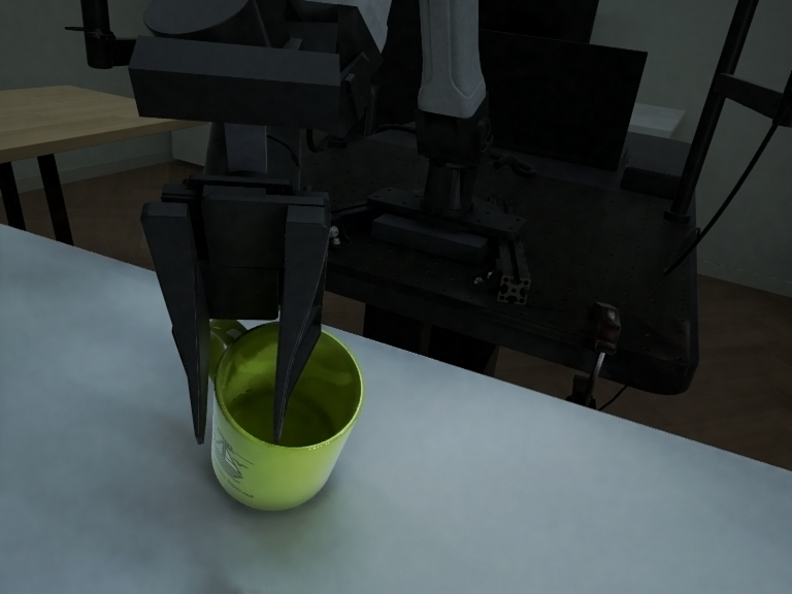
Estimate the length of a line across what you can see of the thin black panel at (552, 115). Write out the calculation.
True size ≈ 24.6 cm
Edge pixels: (546, 157), (563, 40)
Size in the image = sqrt((563 - 546)^2 + (157 - 40)^2) = 118 px
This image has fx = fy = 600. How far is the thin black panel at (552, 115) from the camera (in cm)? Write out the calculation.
Depth = focal length * true size / size in the image = 600 * 24.6 / 118 = 125.1 cm
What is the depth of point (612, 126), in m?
1.232
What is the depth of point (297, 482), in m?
0.354
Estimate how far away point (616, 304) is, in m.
0.655
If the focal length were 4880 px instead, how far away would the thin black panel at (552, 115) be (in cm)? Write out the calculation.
Depth = focal length * true size / size in the image = 4880 * 24.6 / 118 = 1017.4 cm
